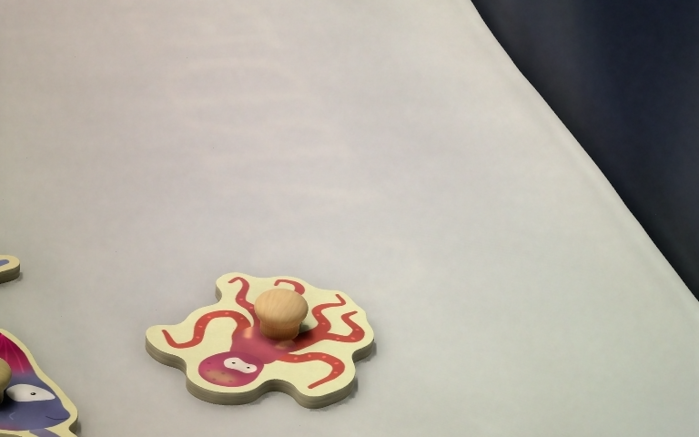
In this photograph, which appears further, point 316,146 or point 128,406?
point 316,146

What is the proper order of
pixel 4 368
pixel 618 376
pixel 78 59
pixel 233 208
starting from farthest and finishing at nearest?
pixel 78 59, pixel 233 208, pixel 618 376, pixel 4 368

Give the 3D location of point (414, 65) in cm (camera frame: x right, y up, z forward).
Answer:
(2.0, 4.7, 82.4)

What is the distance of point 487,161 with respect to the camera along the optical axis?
0.774 meters

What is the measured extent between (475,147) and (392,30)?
0.078 meters

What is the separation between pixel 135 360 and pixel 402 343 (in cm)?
6.9

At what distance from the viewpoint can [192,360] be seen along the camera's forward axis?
0.662 metres

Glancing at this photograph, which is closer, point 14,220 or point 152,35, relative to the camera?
point 14,220

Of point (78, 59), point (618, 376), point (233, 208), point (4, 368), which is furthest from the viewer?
point (78, 59)

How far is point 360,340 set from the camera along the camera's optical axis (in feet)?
2.219

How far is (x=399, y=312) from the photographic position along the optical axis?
27.45 inches

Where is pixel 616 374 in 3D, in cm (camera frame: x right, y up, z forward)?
(6.8, -4.0, 68.0)

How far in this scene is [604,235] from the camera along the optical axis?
742mm

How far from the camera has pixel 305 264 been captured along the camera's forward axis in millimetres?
714

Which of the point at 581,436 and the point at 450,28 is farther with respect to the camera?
the point at 450,28

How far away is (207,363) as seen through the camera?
26.03 inches

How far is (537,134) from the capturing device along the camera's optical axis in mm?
791

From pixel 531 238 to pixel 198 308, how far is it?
0.333 ft

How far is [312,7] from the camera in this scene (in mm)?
854

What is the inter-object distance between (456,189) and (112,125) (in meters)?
0.102

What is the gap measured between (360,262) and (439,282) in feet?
0.073

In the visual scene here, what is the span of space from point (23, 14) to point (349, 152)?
0.414 feet

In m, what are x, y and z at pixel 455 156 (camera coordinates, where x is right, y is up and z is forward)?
(0.031, 0.018, 0.775)
